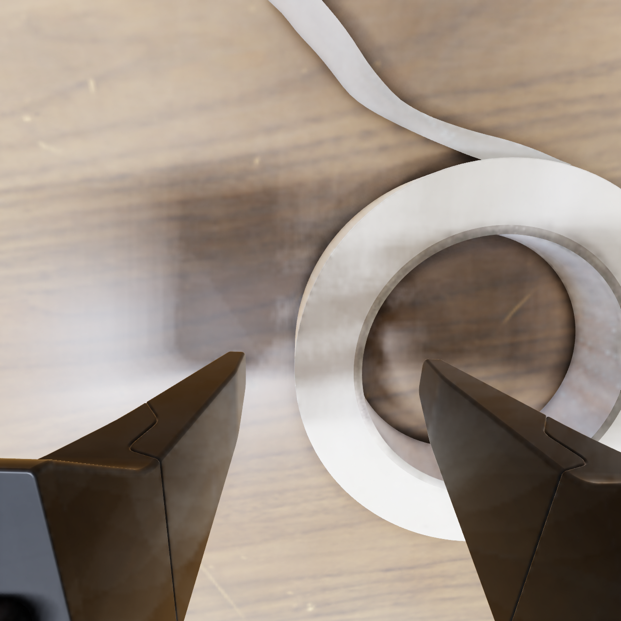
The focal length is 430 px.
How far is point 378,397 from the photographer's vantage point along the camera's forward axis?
0.492 feet

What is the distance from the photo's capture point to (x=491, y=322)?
0.145 meters

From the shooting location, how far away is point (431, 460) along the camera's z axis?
0.141m

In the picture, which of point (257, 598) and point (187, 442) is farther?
point (257, 598)

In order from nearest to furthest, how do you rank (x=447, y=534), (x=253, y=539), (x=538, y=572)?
(x=538, y=572) → (x=447, y=534) → (x=253, y=539)

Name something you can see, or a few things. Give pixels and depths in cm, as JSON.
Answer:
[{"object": "masking tape", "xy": [352, 292], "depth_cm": 11.7}]

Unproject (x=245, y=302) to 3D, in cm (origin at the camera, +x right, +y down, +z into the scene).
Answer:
(-2.2, -0.3, 14.2)

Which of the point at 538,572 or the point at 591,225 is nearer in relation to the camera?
the point at 538,572

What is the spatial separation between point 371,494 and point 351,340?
49 millimetres

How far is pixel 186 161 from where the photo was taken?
0.132 m

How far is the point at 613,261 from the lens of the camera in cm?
11.7

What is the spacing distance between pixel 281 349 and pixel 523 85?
0.368 feet

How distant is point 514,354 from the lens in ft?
0.486

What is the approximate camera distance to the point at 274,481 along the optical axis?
156mm

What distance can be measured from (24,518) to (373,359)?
121mm

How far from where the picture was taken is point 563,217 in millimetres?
115

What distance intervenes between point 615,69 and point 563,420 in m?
0.111

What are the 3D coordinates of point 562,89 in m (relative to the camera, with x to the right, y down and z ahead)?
(0.077, -0.068, 0.131)
